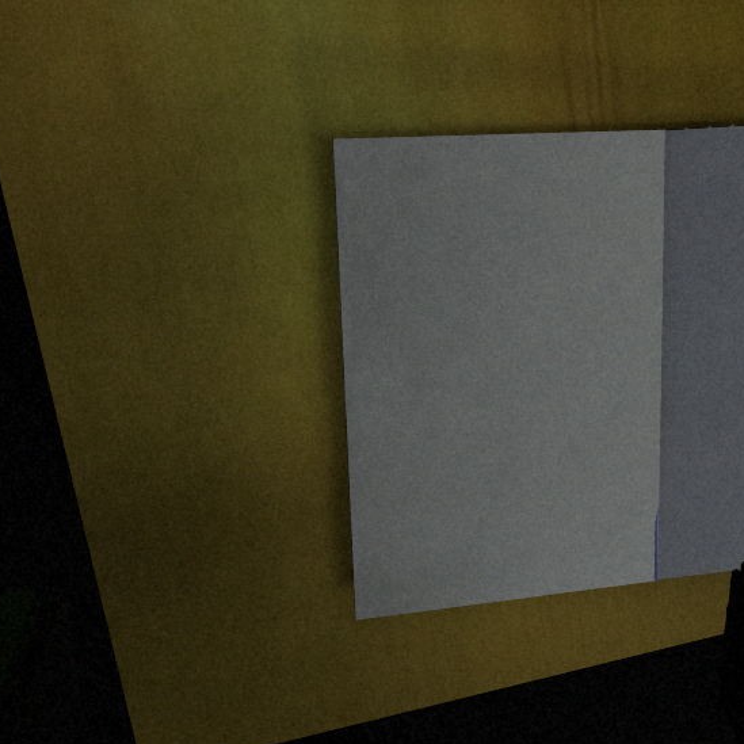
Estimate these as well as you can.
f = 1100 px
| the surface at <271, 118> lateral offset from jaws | left by 5 cm |
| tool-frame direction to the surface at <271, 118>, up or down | down |
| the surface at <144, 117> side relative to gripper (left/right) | left |
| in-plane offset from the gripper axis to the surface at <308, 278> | left by 3 cm, down by 12 cm |
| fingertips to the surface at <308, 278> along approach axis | 42 cm |
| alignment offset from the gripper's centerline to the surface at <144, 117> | left by 11 cm, down by 4 cm |
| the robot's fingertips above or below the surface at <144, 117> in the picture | below |
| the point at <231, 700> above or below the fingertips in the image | below |
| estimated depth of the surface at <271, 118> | 57 cm |
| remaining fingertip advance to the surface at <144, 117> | 43 cm |
